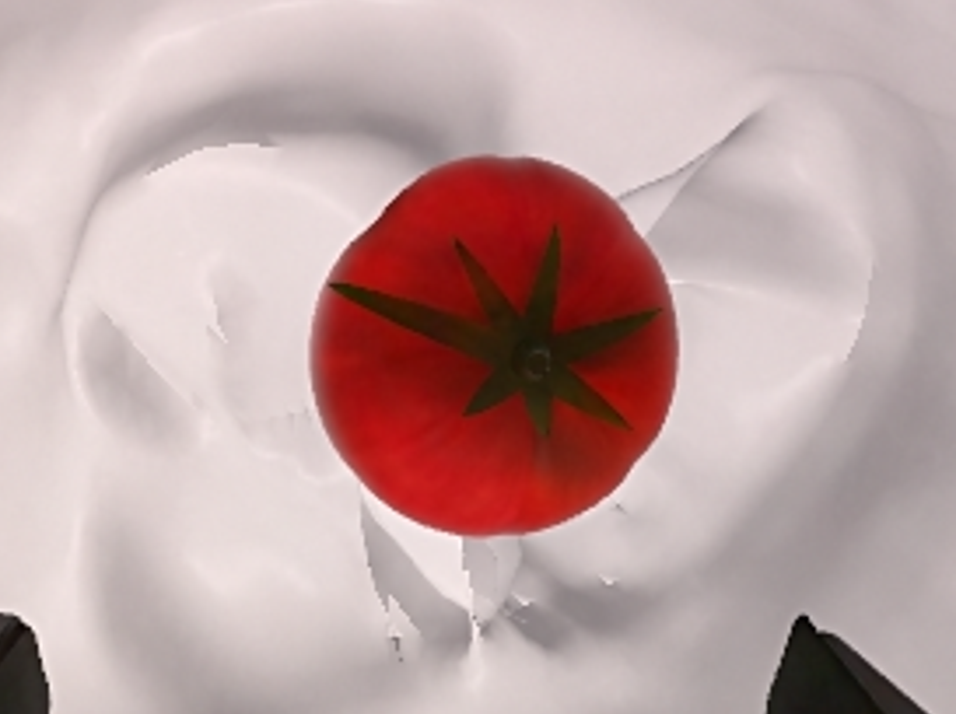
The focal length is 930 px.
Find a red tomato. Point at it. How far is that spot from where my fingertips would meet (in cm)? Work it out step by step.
Where the fingertips would meet: at (406, 684), depth ≈ 9.8 cm
Red tomato: at (460, 393), depth ≈ 16.7 cm
Forward = object depth − fingertip depth = 16.7 − 9.8 = 6.9 cm
Right of the fingertips ≈ 0.8 cm
Down from the fingertips ≈ -2.6 cm
Straight-line distance = √(forward² + right² + down²) = √(6.9² + 0.8² + (-2.6)²) = 7.4 cm
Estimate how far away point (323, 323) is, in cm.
17.9
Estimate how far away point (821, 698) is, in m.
0.087
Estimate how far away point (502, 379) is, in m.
0.168
